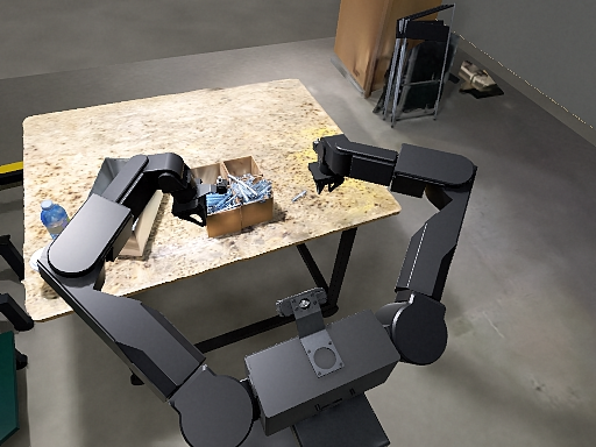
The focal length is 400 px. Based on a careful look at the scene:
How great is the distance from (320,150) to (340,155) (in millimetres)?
84

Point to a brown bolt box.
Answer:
(231, 222)

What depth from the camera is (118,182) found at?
2.712 ft

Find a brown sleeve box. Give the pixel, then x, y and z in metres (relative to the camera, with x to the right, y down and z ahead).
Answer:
(256, 213), at (-0.137, -0.033, 1.334)

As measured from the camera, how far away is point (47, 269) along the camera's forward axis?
0.681 meters

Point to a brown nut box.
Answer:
[228, 165]

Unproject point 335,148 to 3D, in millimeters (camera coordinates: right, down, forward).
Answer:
(91, -182, 974)

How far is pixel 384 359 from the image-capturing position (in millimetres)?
721

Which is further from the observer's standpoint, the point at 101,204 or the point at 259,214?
the point at 259,214

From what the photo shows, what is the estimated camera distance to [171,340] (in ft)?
2.280

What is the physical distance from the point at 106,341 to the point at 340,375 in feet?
1.345

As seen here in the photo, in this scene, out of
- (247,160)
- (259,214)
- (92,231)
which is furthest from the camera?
(247,160)

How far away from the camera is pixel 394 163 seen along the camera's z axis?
3.078ft

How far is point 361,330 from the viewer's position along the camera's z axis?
0.756m

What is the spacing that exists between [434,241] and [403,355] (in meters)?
0.247

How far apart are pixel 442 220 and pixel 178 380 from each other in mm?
606

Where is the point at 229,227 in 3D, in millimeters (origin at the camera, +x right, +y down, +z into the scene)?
(-223, 13, 1319)

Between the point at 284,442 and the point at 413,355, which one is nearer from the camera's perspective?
the point at 413,355

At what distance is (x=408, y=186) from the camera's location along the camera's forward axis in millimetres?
937

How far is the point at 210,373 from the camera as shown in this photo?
0.668m
